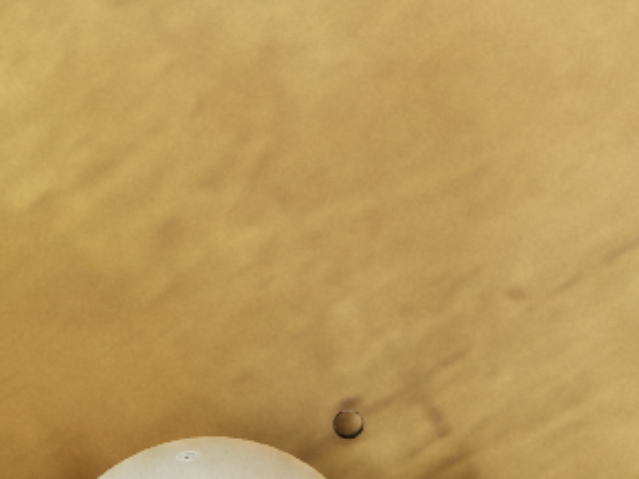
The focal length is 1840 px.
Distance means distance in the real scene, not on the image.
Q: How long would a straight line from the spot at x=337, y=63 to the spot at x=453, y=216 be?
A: 25 millimeters
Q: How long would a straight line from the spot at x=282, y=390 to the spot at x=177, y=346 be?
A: 15 millimeters
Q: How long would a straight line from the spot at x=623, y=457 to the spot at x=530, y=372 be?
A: 18 millimeters
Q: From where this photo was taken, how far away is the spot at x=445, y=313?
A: 245 millimeters
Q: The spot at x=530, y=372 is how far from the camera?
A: 247 millimeters
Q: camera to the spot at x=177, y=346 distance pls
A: 245 millimeters
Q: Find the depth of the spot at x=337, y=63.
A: 237 millimeters
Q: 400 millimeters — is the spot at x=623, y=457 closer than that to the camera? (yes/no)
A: yes
